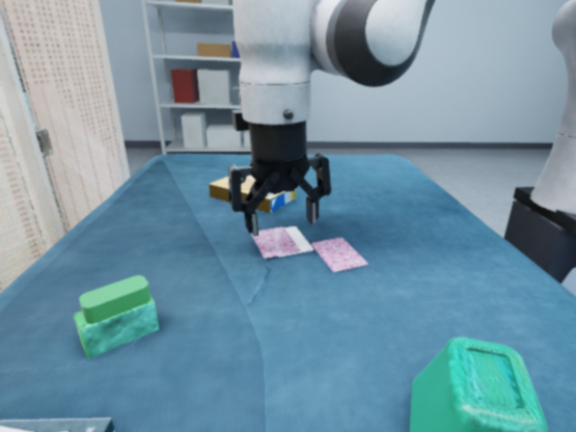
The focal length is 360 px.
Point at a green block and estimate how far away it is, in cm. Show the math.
Location: (101, 323)
Endpoints: (105, 285), (125, 343)
Apparent size = sqrt((125 - 105)^2 + (343 - 285)^2) = 61 px
Actual size: about 6.2 cm
Distance = focal length * actual size / apparent size = 360 * 6.2 / 61 = 36.6 cm
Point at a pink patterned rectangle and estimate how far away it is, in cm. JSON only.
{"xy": [341, 250], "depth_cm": 54.3}
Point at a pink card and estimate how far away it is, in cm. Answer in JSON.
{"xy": [272, 240], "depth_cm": 55.9}
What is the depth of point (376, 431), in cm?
28.7
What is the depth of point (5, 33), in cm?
53.2
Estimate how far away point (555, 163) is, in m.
0.682
